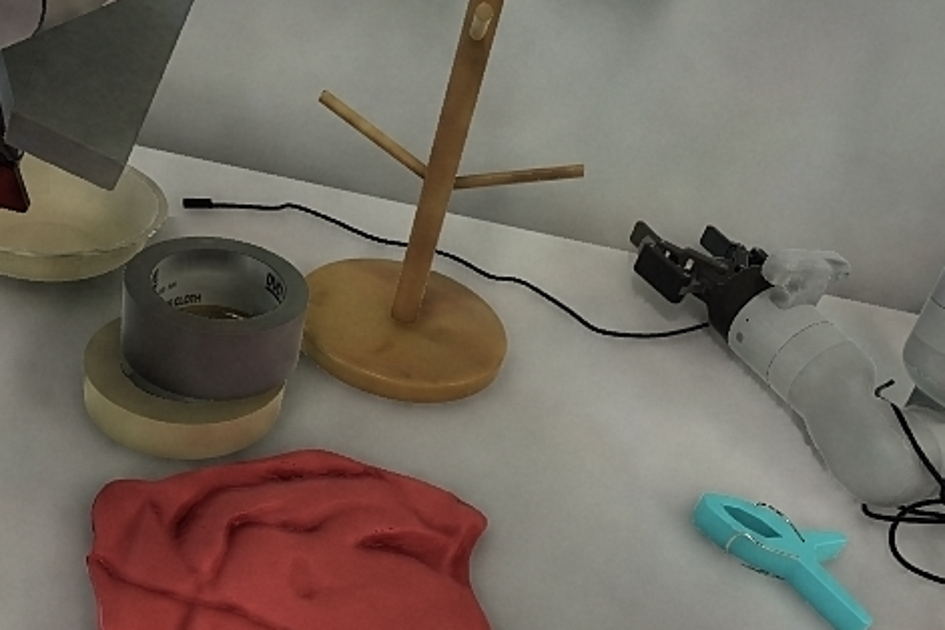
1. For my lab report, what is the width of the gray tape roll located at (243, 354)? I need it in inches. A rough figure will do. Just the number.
4
